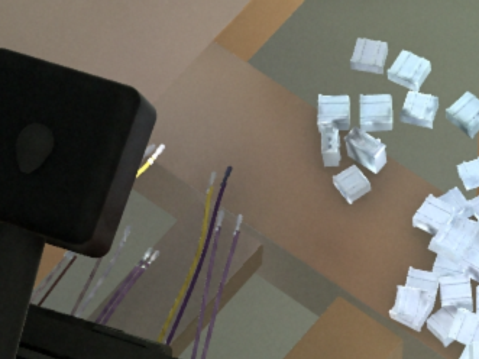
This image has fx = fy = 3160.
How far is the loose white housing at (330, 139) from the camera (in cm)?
95.5
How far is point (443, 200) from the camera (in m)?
0.940
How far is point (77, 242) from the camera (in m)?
0.773
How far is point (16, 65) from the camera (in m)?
0.782
